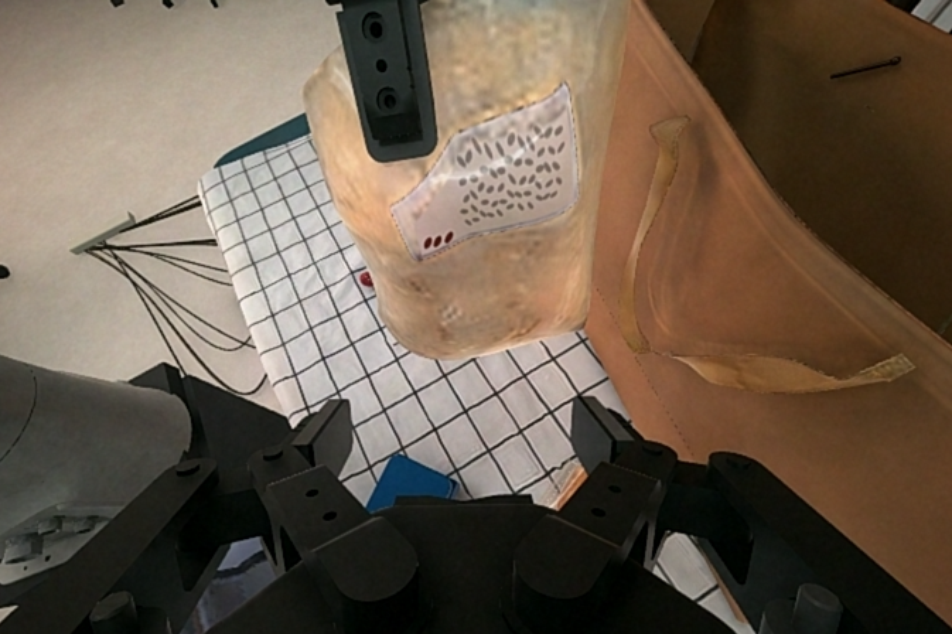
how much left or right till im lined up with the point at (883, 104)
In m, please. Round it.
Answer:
right: 0.24 metres
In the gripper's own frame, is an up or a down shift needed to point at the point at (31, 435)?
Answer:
down
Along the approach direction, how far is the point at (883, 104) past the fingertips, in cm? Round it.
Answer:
about 10 centimetres
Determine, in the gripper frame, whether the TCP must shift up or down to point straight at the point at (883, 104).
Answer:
up
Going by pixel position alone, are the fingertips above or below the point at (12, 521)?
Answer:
above
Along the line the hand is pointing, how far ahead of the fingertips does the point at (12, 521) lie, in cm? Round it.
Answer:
about 13 centimetres
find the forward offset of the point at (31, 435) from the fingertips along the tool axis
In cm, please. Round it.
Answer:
about 13 centimetres
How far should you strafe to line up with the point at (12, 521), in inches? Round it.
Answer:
left: 15 inches
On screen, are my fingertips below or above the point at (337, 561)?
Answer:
above
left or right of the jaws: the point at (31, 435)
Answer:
left
